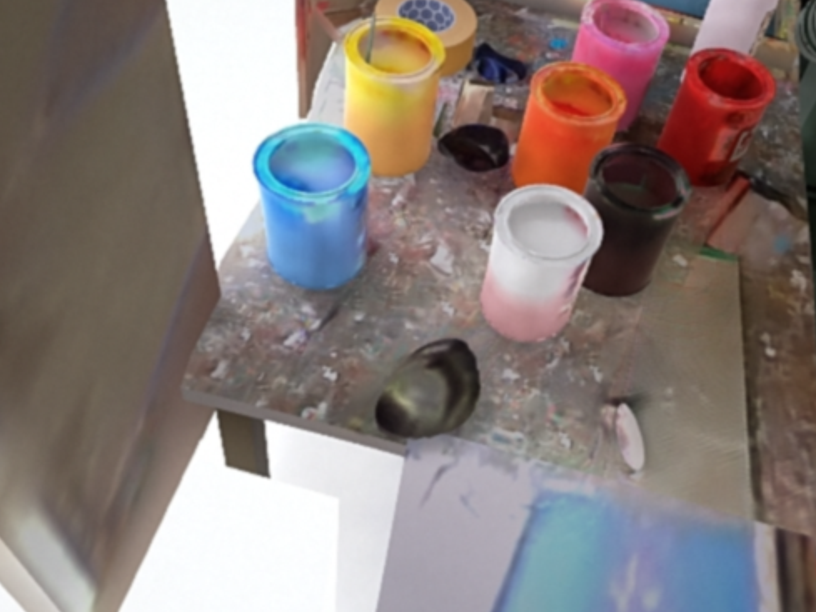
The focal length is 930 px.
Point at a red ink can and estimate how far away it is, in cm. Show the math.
Location: (730, 77)
Opposite edges: (676, 97), (752, 136)
Apparent span = √((752 − 676)² + (136 − 97)²) = 85 px
Physical span ≈ 10.8 cm
Depth = focal length × physical span / apparent span = 930 × 10.8 / 85 = 118.2 cm
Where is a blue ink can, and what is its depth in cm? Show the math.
Location: (301, 215)
Opposite edges: (311, 121), (311, 288)
Apparent span = 288 − 121 = 167 px
Physical span ≈ 17.8 cm
Depth = focal length × physical span / apparent span = 930 × 17.8 / 167 = 99.1 cm
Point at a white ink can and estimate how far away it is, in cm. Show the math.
Location: (548, 222)
Opposite edges: (503, 335), (563, 188)
Apparent span = √((563 − 503)² + (335 − 188)²) = 159 px
Physical span ≈ 17.2 cm
Depth = focal length × physical span / apparent span = 930 × 17.2 / 159 = 100.6 cm
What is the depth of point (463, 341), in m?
1.02
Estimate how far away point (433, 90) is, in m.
1.08
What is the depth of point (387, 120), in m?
1.08
